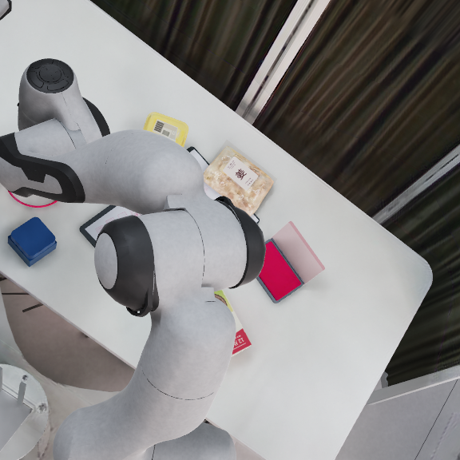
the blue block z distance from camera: 144 cm
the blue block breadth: 8 cm
